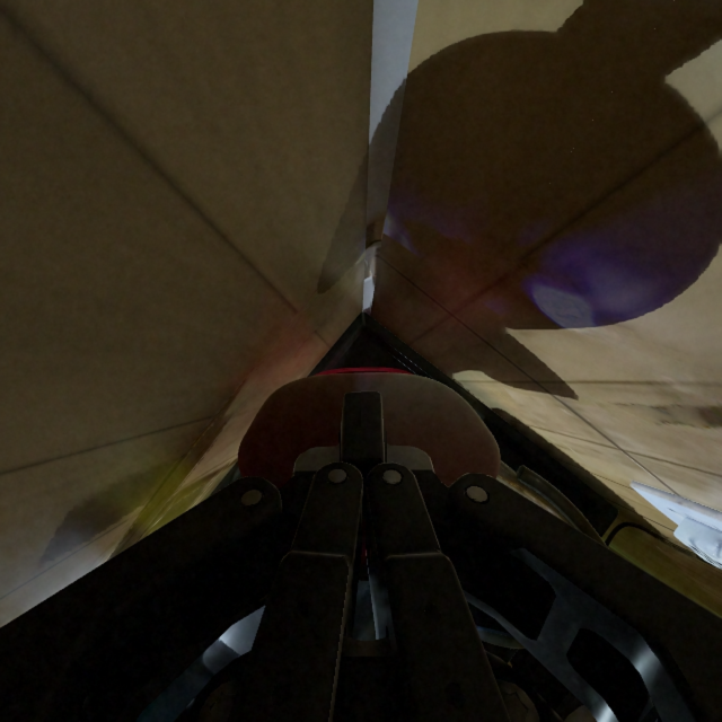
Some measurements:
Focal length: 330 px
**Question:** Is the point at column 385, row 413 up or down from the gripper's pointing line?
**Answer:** In the gripper's frame, pointing straight at the point at column 385, row 413 requires the gripper to move down.

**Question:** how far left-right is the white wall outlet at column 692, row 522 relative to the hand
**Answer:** 27.9 centimetres right or so.

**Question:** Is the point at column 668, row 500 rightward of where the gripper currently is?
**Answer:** Yes

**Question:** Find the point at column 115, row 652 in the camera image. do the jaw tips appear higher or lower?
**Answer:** The jaw tips are higher in the camera image.

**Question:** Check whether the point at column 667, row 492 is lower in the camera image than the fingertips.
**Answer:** Yes.

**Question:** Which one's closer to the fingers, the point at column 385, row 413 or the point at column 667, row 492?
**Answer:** That's the point at column 385, row 413.

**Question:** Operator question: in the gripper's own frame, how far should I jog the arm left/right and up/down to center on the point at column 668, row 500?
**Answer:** Move the gripper 26.4 centimetres right and 16.0 centimetres down.

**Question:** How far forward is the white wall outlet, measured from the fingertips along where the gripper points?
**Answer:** That'd be 9.4 centimetres.

